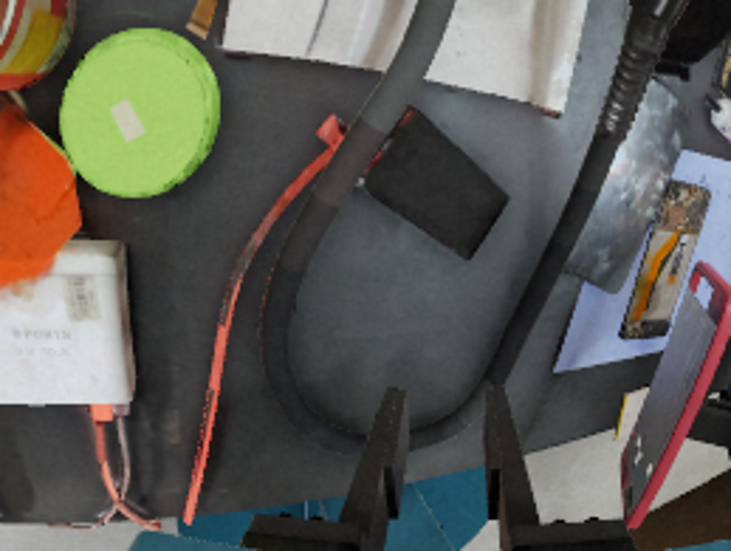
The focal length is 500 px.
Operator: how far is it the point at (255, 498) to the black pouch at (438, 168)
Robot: approx. 10.5 in
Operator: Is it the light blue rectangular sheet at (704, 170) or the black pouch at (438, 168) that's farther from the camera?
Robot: the light blue rectangular sheet
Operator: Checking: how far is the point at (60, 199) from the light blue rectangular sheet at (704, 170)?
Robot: approx. 18.1 in
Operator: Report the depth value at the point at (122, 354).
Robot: approx. 9.7 in
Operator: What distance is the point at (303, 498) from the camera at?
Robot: approx. 14.1 in
